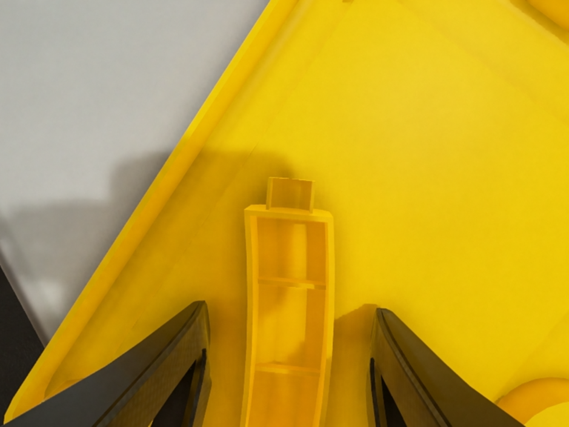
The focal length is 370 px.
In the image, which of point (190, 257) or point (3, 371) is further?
point (3, 371)

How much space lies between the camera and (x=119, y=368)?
6.3cm

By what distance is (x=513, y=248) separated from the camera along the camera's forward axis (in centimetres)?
9.6

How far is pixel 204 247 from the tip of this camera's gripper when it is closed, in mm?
31

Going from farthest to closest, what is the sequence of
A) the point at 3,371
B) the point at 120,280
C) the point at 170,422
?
the point at 3,371 > the point at 120,280 > the point at 170,422

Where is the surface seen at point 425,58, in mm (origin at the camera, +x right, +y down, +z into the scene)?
(35, -39, 92)

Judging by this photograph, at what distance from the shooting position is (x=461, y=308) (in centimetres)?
9.9

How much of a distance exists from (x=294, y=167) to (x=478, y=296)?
60 millimetres

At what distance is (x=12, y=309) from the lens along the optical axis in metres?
0.32

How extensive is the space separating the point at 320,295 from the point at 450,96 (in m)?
0.06

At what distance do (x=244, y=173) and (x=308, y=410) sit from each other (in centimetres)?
6.7

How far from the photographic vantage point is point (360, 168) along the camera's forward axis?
96 mm

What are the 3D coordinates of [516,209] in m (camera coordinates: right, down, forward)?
(0.060, -0.001, 0.095)

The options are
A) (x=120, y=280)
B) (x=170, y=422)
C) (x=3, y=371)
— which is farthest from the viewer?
(x=3, y=371)

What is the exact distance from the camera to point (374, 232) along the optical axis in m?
0.10

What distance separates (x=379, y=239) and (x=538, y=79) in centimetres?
5.6

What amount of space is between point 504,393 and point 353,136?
0.272 ft

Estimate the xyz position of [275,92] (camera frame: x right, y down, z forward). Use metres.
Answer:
(-0.002, -0.032, 0.096)

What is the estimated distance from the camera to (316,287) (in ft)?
0.30

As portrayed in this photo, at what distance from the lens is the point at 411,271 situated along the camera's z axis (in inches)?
3.88

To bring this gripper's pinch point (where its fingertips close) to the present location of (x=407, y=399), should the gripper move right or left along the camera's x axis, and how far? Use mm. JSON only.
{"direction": "right", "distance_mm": 20}

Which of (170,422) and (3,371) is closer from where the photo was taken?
(170,422)

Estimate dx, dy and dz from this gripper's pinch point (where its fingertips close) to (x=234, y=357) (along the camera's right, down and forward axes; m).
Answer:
(-0.015, 0.011, 0.007)

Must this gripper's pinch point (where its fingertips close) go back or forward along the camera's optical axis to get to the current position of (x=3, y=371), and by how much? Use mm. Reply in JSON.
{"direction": "forward", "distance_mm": 225}

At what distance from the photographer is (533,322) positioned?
0.10 meters

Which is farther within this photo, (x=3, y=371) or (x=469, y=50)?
(x=3, y=371)

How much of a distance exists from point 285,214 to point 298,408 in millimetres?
58
